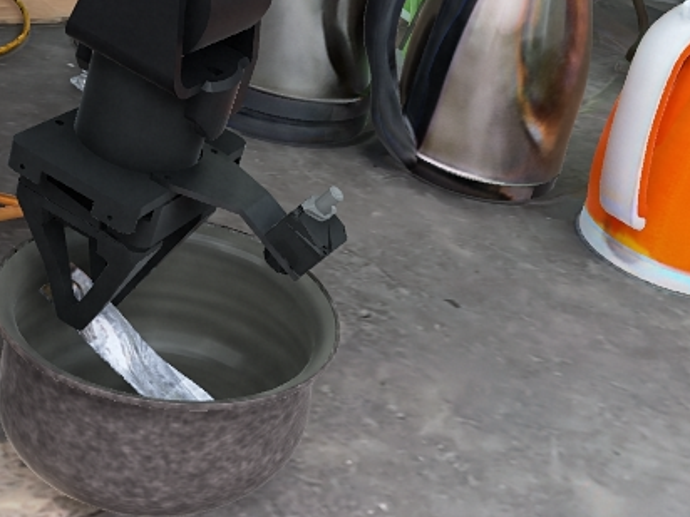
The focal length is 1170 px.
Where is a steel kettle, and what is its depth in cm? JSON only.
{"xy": [511, 107], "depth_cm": 91.7}
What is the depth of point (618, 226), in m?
0.90
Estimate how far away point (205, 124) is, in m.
0.50
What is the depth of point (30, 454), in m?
0.54
